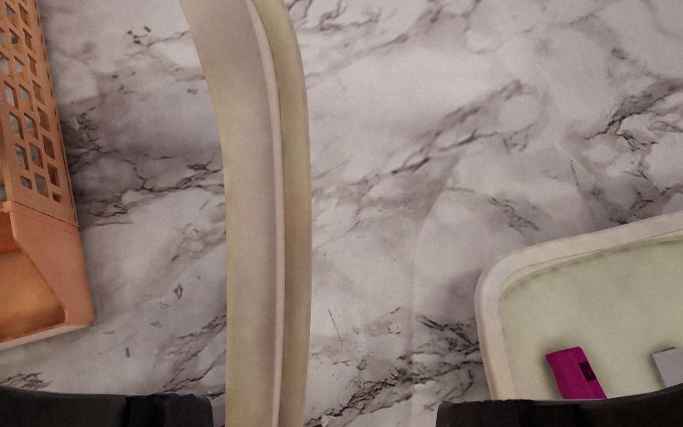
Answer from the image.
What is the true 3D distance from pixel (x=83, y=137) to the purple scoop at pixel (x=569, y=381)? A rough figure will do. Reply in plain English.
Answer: My estimate is 38cm.
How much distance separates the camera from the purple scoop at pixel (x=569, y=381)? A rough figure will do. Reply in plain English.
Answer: Maybe 35cm.
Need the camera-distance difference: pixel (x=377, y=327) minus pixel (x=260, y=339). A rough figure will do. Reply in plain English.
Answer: Around 22cm deeper.
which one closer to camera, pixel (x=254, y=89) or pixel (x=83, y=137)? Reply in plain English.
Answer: Going with pixel (x=254, y=89).
